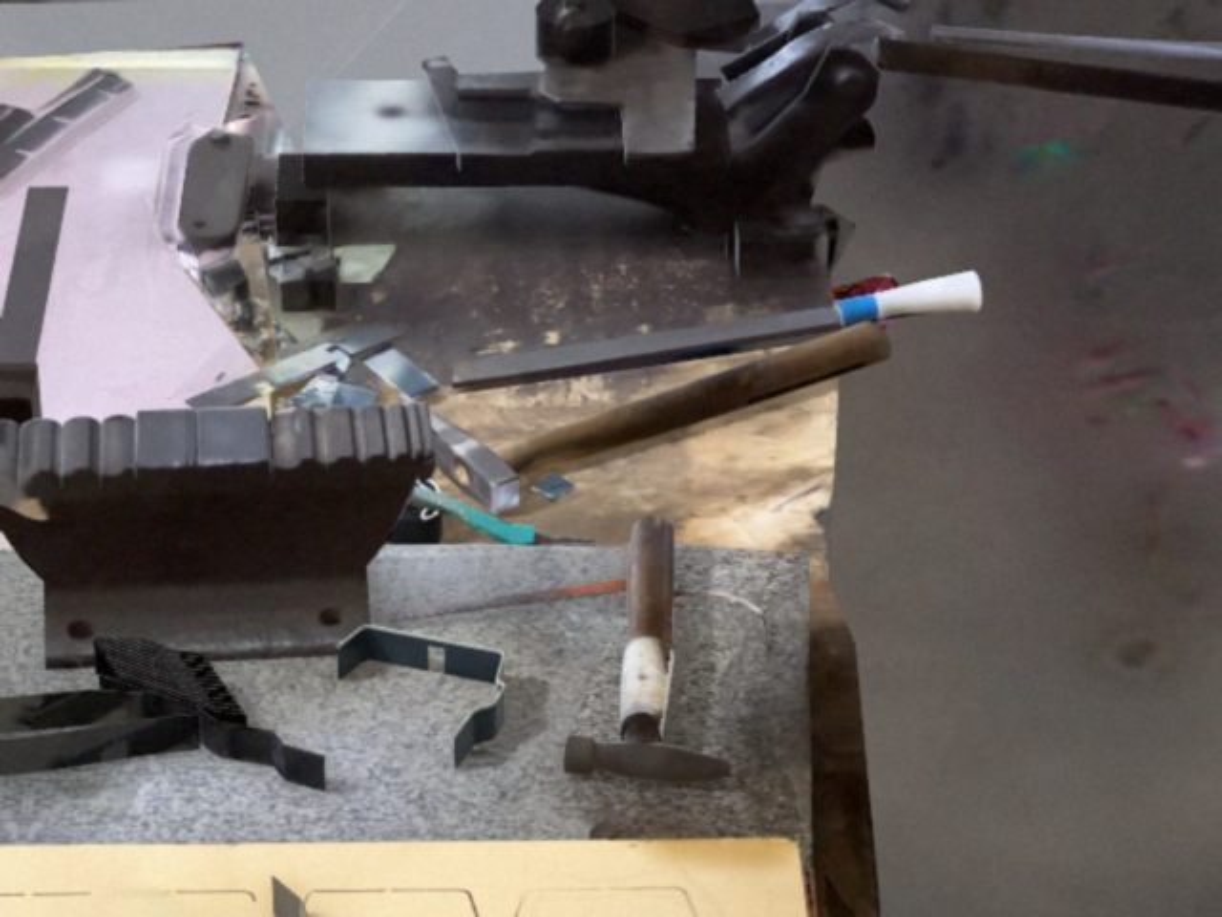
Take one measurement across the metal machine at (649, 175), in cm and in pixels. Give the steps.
True size ~ 45.9 cm
Opposite edges: (259, 231), (876, 144)
Apparent size = sqrt((876 - 259)**2 + (231 - 144)**2) = 623 px
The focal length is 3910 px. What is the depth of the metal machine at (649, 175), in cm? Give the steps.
Distance = focal length * true size / apparent size = 3910 * 45.9 / 623 = 288.1 cm
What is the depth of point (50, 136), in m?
2.877
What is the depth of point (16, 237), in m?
2.761
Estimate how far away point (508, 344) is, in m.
2.629
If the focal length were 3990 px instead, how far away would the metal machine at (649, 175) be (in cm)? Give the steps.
Distance = focal length * true size / apparent size = 3990 * 45.9 / 623 = 294.0 cm
